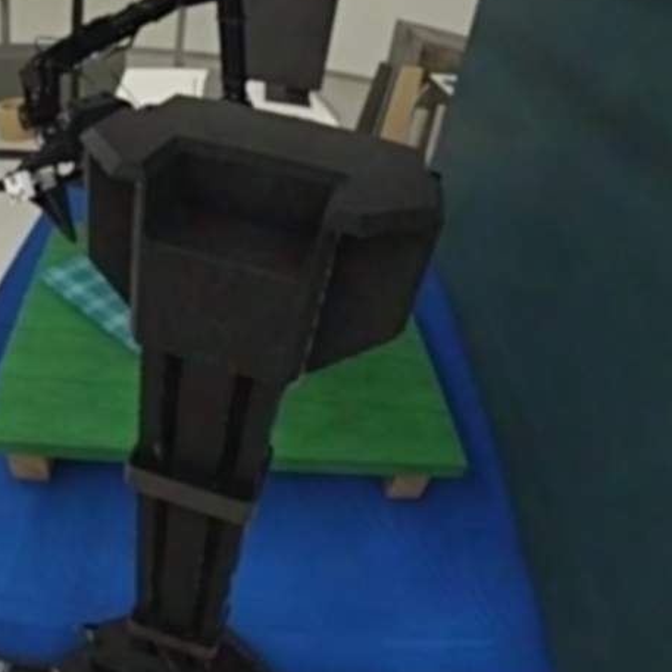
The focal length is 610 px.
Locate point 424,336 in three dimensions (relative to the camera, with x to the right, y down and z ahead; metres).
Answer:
(0.136, -0.001, 0.935)

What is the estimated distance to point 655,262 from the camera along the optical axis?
1.797 feet

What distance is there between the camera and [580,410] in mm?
640

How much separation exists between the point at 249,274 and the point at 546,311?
2.196ft

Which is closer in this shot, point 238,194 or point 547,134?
point 238,194

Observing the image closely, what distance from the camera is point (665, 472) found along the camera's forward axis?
0.487 meters

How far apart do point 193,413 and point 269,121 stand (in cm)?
9.5

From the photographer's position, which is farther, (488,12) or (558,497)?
(488,12)

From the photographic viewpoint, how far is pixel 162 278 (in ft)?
0.476

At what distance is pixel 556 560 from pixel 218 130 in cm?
58.8

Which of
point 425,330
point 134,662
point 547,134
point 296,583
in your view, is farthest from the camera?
point 425,330

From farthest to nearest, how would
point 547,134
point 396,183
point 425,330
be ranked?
point 425,330
point 547,134
point 396,183

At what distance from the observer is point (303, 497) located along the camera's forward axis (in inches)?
25.37

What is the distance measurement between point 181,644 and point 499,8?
1056mm

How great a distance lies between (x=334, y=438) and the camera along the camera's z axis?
605mm

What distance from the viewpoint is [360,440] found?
2.008ft

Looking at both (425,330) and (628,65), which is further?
(425,330)

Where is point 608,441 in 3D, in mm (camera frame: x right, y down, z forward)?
(282, 100, 580)

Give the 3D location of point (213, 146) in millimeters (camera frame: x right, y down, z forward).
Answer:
(-30, -49, 150)

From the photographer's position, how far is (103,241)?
0.165 meters

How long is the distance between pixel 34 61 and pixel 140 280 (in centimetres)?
62.3

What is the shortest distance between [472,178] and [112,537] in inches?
31.86

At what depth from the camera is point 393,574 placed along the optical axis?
0.595 meters
